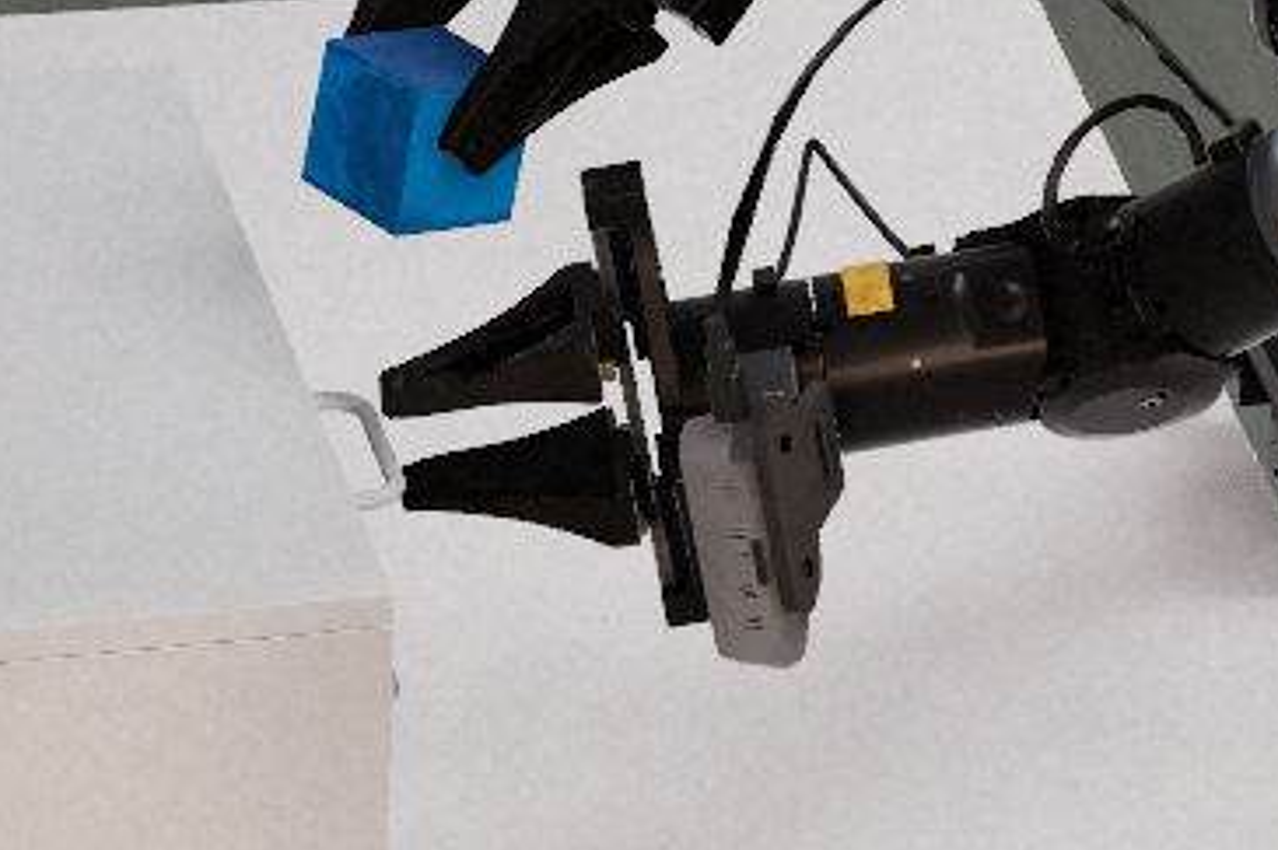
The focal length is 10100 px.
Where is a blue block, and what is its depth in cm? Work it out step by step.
Pixel: (397, 117)
Opposite edges: (397, 31), (422, 234)
Size in the image = √((422 - 397)² + (234 - 31)²) = 205 px
Actual size ≈ 6.7 cm
Depth = focal length × actual size / size in the image = 10100 × 6.7 / 205 = 330.1 cm
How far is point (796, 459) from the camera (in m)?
3.08
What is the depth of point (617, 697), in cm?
356.0
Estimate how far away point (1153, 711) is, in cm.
356.6
